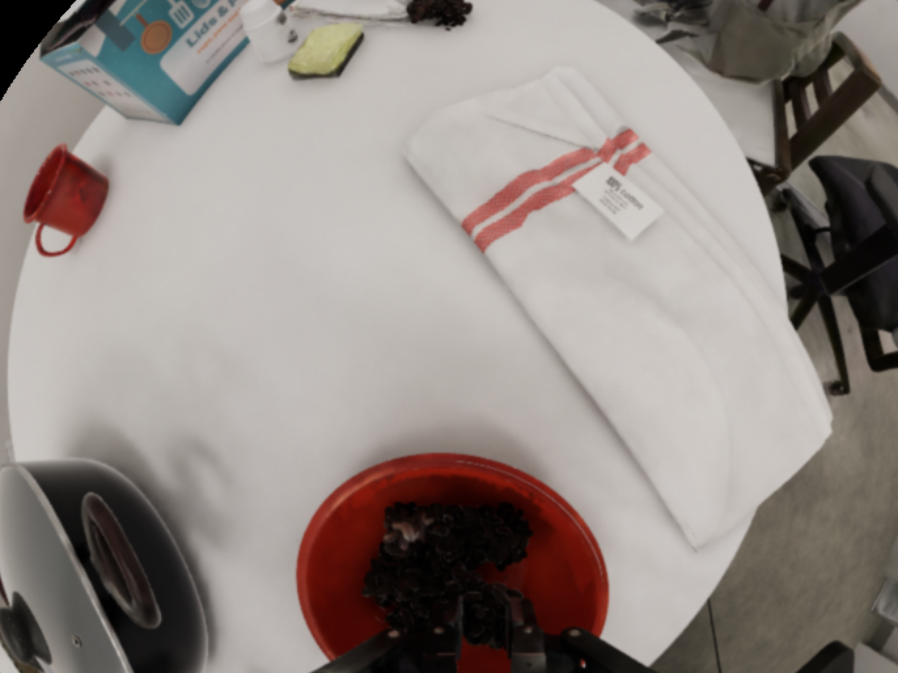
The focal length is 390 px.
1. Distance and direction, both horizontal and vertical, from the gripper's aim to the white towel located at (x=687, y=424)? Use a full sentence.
To aim the arm at the white towel located at (x=687, y=424), jog it 127 millimeters to the right and 91 millimeters up.
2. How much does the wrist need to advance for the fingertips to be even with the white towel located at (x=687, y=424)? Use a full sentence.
Counting only the direction the gripper points, the white towel located at (x=687, y=424) is ahead of the jaw tips by 35 millimeters.
